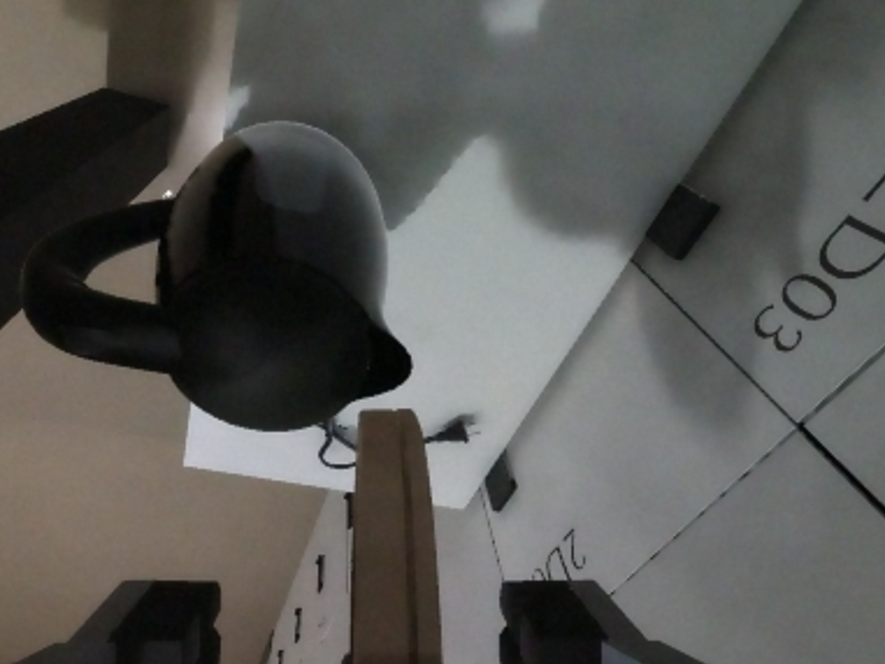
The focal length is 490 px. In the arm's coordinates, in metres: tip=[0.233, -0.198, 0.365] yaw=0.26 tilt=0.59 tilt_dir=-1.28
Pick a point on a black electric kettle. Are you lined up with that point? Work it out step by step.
Black electric kettle: at (289, 261)
Going straight down, the gripper lands at: (357, 112)
Error right in the image: about -0.033 m
Error up in the image: about -0.023 m
Image right, in the arm's axes = (cos(yaw), sin(yaw)) = (cos(0.26), sin(0.26)) = (0.966, 0.257)
Image up, in the arm's axes = (-sin(yaw), cos(yaw)) = (-0.257, 0.966)
Move = error right * image right + error up * image up = -0.033 * (0.966, 0.257) + (-0.023) * (-0.257, 0.966) = (-0.026, -0.031) m
New position = tip + move = (0.233, -0.198) + (-0.026, -0.031) = (0.207, -0.229) m
Length of the move = sqrt((-0.026)^2 + (-0.031)^2) = 0.040 m
Lined up (within 0.02 m)? 0.040 >= 0.02, so no
